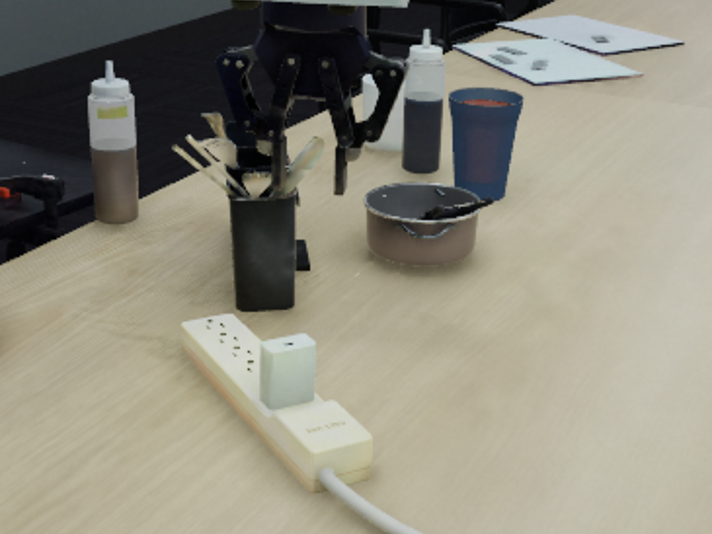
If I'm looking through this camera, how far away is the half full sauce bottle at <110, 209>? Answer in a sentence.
The half full sauce bottle at <110, 209> appears at a camera distance of 131.5 centimeters.
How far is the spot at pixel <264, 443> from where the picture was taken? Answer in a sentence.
The spot at pixel <264, 443> sits 90.2 centimeters from the camera.
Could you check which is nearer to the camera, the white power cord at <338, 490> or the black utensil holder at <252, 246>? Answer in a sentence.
For the white power cord at <338, 490> versus the black utensil holder at <252, 246>, closer to the camera is the white power cord.
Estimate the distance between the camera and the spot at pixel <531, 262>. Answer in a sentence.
The camera's distance to the spot at pixel <531, 262> comes out to 125.5 centimeters.
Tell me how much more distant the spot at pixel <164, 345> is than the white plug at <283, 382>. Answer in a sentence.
In this image, the spot at pixel <164, 345> is behind the white plug at <283, 382> by roughly 15.9 centimeters.
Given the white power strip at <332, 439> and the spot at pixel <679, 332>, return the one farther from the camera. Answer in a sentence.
When the white power strip at <332, 439> and the spot at pixel <679, 332> are compared by camera distance, the farther is the spot at pixel <679, 332>.
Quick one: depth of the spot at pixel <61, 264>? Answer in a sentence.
In camera coordinates, the spot at pixel <61, 264> has a depth of 121.8 centimeters.
